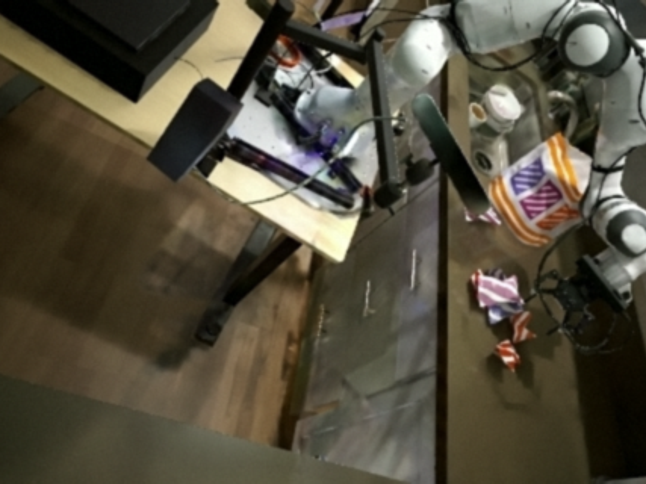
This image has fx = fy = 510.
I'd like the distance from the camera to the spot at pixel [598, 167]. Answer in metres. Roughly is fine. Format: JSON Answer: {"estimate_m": 1.1}
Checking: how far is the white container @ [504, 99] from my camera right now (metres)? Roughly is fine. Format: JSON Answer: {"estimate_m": 2.1}
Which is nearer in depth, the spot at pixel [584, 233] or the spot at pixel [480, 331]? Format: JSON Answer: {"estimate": "spot at pixel [480, 331]"}
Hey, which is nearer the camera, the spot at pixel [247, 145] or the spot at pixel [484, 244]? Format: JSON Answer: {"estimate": "spot at pixel [247, 145]"}
